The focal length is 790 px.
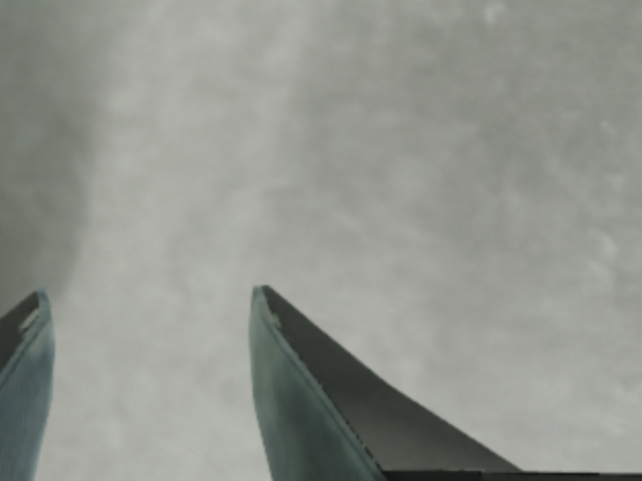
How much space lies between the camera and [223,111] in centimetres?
27.1

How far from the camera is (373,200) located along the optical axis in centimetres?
27.0

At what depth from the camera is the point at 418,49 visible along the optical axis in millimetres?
276

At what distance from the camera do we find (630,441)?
26.6cm

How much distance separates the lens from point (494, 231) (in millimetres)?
270

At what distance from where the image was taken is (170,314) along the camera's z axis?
0.263m

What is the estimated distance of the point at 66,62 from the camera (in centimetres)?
27.0

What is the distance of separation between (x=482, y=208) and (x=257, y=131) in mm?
77

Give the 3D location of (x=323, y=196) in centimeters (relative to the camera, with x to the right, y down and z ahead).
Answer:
(0.0, -1.5, 26.9)

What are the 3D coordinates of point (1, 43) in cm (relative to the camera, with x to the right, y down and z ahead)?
(-11.5, -7.2, 27.0)

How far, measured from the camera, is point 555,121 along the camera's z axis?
0.275m

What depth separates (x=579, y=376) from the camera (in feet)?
0.876

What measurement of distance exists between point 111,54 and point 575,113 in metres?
0.155

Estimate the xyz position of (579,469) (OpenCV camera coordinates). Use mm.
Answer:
(77, 71, 264)

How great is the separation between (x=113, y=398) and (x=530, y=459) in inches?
5.27
